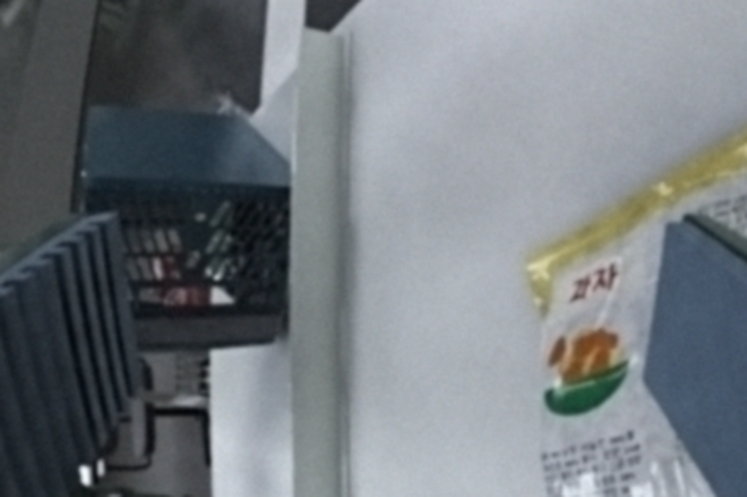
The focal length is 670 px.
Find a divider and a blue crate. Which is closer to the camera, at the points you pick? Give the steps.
Divider: pixel (315, 464), depth ≈ 54.3 cm
Blue crate: pixel (187, 158), depth ≈ 61.8 cm
Comparison: 54.3 < 61.8
Closer to the camera: divider
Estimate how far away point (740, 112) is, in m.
0.252
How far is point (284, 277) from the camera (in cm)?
65.1
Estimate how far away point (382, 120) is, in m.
0.517
